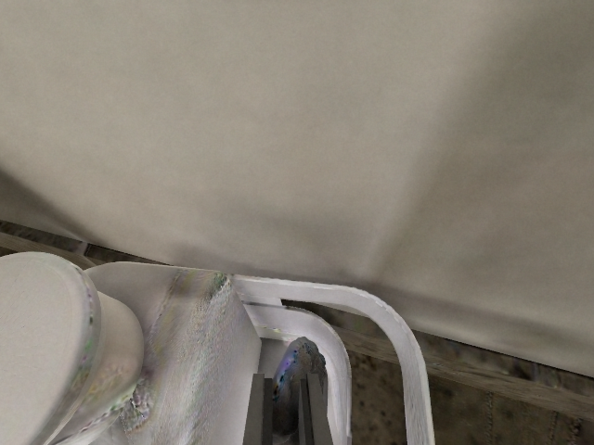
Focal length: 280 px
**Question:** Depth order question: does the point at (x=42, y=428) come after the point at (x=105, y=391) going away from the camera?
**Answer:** No.

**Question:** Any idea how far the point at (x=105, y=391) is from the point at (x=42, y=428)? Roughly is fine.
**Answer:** Approximately 2 cm.

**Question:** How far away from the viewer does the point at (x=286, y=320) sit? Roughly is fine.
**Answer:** Approximately 18 cm.

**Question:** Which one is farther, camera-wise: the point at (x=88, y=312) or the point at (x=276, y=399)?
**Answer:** The point at (x=276, y=399).

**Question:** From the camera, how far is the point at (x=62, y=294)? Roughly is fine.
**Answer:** Approximately 7 cm.

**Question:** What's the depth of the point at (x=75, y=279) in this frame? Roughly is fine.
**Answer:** Approximately 7 cm.

